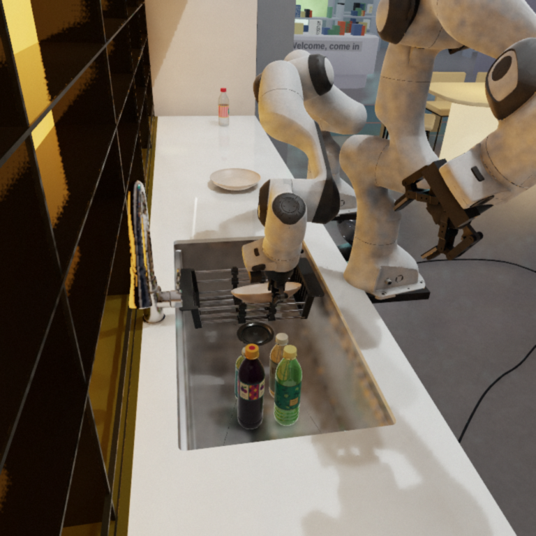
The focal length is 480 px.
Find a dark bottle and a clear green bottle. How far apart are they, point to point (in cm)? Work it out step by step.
Dark bottle: at (254, 397), depth ≈ 108.8 cm
Clear green bottle: at (289, 396), depth ≈ 110.7 cm
Gap across the image ≈ 8.2 cm
Depth gap = 110.7 - 108.8 = 1.9 cm
Straight-line distance = √(gap across the image² + depth gap²) = √(8.2² + 1.9²) = 8.4 cm
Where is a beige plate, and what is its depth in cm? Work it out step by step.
Pixel: (245, 182)
Edges: (210, 179), (260, 179)
Span in the image = 260 - 210 = 50 px
Real span ≈ 19.7 cm
Depth = focal length × real span / span in the image = 480 × 19.7 / 50 = 189.1 cm
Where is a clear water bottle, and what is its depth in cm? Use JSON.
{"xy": [222, 97], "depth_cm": 251.9}
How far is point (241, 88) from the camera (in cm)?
274.1
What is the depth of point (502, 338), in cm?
244.6
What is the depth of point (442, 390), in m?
2.117
